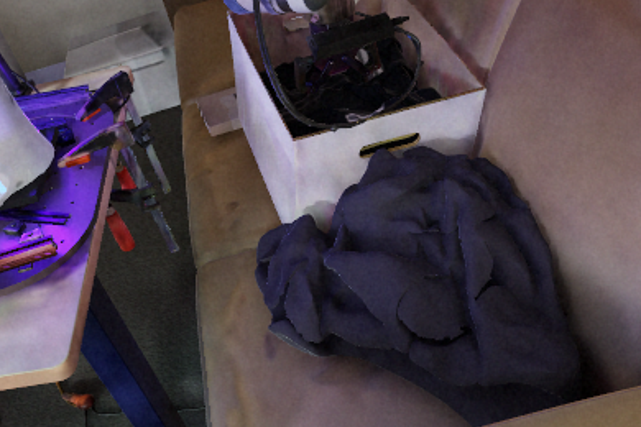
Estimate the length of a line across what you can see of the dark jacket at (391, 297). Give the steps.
Physical span ~ 39.4 cm
Endpoints: (269, 330), (551, 255)
Apparent span = sqrt((551 - 269)**2 + (330 - 255)**2) = 292 px
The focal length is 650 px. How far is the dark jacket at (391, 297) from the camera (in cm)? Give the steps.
Distance = focal length * physical span / apparent span = 650 * 39.4 / 292 = 87.7 cm
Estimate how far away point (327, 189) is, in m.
1.055
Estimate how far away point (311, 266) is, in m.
0.972
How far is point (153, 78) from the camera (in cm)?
246.5
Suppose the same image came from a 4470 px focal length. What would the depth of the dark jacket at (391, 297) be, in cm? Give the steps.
Distance = focal length * physical span / apparent span = 4470 * 39.4 / 292 = 603.1 cm
